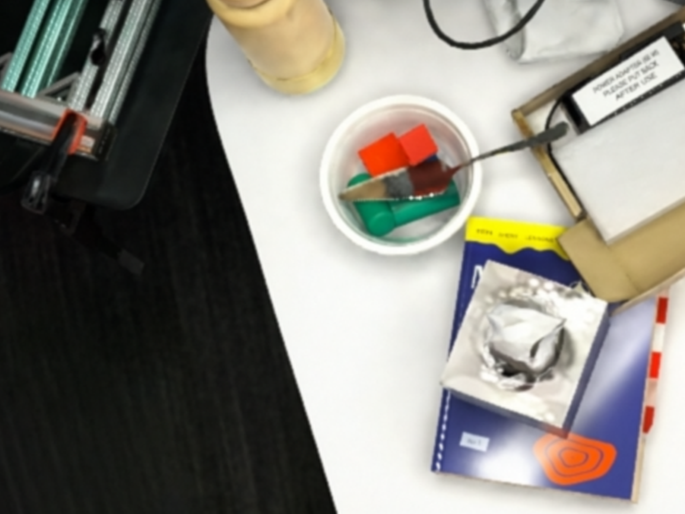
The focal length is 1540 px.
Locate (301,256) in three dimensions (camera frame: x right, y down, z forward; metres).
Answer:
(-0.040, -0.001, 1.508)

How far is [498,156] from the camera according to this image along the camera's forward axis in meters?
1.490

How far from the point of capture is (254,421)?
228.1 cm

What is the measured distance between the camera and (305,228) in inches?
59.56

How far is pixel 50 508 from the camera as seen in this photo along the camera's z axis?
2.314 metres

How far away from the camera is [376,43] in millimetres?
1539

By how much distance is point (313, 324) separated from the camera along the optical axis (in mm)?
1491

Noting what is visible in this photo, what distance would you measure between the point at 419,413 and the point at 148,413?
0.940 meters

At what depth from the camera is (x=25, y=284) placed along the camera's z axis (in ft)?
7.864

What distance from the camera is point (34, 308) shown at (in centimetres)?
238.6

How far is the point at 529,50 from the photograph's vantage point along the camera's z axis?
4.873 ft

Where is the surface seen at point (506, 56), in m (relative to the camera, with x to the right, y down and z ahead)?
(0.162, -0.198, 1.510)

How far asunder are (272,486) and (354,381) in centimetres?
82.1

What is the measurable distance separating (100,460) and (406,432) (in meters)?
0.970

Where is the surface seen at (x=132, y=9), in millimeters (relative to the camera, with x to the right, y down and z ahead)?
(-210, -248, 1550)

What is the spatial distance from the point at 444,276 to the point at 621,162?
0.666 feet
